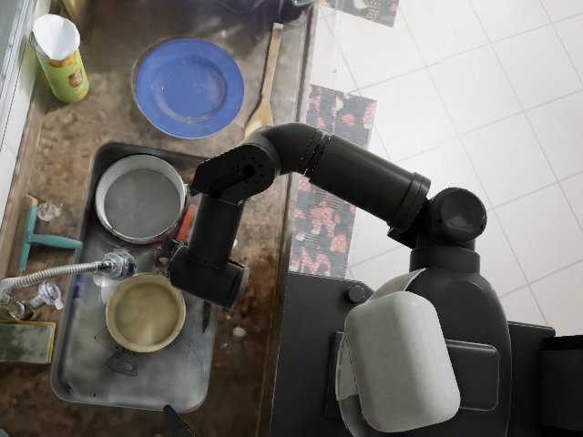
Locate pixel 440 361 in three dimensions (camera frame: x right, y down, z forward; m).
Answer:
(0.171, 0.165, 0.716)

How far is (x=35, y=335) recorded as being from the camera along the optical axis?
3.857ft

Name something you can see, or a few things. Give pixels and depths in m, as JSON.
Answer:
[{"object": "saucepan", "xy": [155, 208], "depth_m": 1.426}, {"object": "green chips can", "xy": [58, 61], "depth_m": 1.146}, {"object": "teal squeegee", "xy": [21, 249], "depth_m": 1.226}, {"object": "cream pot", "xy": [132, 310], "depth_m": 1.384}, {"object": "blue plate", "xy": [174, 86], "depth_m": 1.370}, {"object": "orange handled knife", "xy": [182, 233], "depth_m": 1.433}]

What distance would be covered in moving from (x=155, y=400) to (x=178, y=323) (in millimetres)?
170

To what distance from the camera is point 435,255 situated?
898 mm

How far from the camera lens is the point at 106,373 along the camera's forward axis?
53.07 inches

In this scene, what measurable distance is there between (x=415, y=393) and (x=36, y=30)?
35.91 inches

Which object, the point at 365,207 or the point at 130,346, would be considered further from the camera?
the point at 130,346

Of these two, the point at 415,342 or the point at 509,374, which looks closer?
the point at 415,342

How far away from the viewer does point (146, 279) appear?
4.506ft

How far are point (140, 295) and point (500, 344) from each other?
2.700 ft

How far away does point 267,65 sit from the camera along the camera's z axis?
4.671 ft

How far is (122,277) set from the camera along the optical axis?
104.8 centimetres

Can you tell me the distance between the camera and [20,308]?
1146 mm

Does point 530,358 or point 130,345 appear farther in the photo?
point 130,345

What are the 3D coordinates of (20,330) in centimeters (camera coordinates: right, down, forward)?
(-51.0, 21.2, 117.2)

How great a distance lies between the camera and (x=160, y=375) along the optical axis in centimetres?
136.8

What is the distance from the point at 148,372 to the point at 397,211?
735 mm
